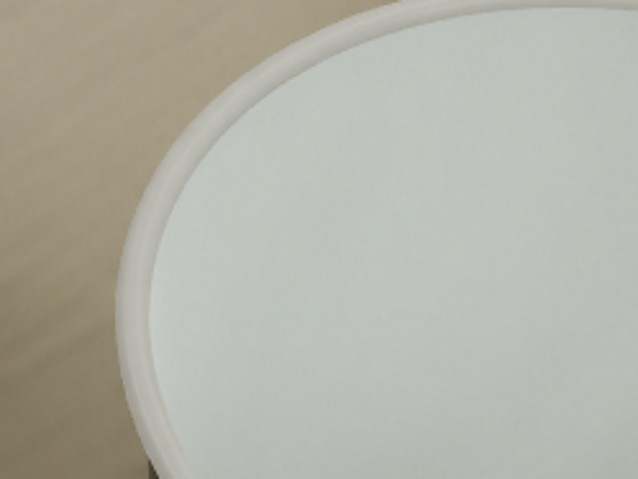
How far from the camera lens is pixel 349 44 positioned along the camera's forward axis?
0.54 meters

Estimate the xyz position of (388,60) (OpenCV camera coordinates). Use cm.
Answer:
(0.6, -1.6, 54.6)

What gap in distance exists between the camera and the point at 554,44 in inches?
21.71

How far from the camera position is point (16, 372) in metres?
0.66

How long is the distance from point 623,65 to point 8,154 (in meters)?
0.14

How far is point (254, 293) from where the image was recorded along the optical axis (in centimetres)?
55.0

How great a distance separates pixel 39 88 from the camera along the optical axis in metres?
0.69

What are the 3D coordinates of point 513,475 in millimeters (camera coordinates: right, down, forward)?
(18, 22, 583)

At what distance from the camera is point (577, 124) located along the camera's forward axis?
557mm

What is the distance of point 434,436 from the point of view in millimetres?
577

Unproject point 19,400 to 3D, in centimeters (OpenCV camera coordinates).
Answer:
(-3.1, 1.7, 65.5)

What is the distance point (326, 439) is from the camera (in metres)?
0.57

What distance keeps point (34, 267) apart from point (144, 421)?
0.16 m

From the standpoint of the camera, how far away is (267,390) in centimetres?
56.0

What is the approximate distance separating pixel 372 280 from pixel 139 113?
0.425 feet
